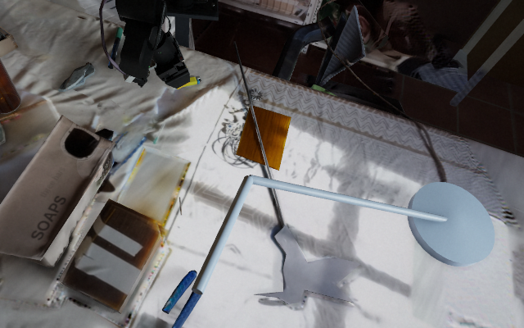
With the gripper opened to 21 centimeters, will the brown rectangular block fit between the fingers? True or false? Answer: True
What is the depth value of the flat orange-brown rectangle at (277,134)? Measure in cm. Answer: 96 centimeters
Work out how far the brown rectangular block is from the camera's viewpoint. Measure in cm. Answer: 74 centimeters
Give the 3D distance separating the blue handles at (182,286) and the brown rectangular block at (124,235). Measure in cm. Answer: 15 centimeters
